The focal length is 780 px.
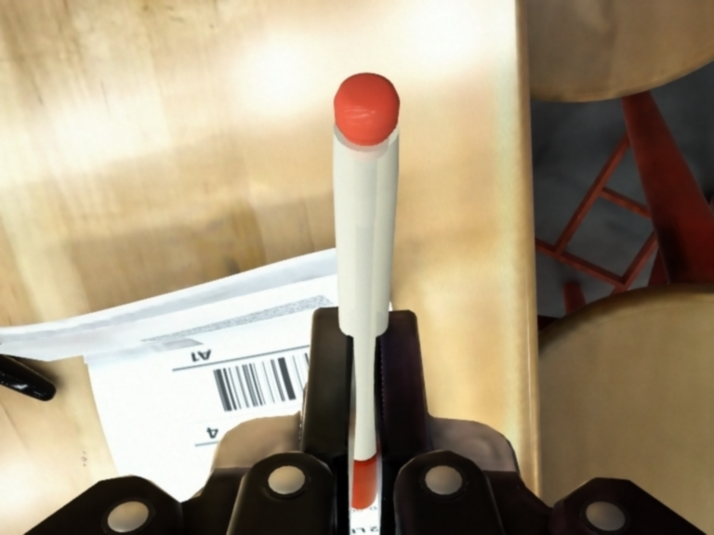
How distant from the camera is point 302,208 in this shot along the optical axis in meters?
0.282

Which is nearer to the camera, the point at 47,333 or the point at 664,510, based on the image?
the point at 664,510

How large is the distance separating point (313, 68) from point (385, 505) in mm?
182

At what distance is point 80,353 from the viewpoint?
29.4cm

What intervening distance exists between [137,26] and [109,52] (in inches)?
0.58

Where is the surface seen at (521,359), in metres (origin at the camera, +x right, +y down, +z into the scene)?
(0.062, 0.035, 0.294)

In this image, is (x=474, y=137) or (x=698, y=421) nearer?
(x=474, y=137)

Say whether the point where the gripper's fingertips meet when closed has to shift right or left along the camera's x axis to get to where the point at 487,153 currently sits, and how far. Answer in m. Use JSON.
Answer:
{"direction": "right", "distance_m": 0.043}

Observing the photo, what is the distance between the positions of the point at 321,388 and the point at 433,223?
6.61 inches

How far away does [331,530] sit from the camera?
0.091 meters

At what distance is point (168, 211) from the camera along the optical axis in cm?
29.3

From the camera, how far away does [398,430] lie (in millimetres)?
107

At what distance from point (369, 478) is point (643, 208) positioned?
37.35 inches

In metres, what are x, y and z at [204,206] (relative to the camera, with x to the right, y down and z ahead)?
(-0.057, -0.023, 0.289)

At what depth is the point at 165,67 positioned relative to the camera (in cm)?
26.7

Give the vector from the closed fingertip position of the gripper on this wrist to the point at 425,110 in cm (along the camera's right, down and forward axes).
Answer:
(2.2, -6.7, 11.8)

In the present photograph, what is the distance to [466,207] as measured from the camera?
0.889 ft

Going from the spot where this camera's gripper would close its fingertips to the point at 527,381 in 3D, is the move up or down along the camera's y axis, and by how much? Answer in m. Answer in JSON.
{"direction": "down", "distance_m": 0.029}

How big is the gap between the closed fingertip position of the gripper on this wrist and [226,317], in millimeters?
144

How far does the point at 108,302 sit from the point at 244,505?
24.2 centimetres

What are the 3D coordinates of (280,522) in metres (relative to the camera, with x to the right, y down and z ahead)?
(-0.009, 0.029, 0.089)

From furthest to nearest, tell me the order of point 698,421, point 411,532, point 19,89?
point 698,421, point 19,89, point 411,532

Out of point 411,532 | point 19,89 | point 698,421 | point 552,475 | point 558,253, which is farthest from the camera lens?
point 558,253

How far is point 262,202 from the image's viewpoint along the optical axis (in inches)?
11.18

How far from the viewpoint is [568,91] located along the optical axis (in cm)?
55.3

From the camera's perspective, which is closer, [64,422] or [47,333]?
[47,333]

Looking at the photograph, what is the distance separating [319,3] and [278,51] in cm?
2.1
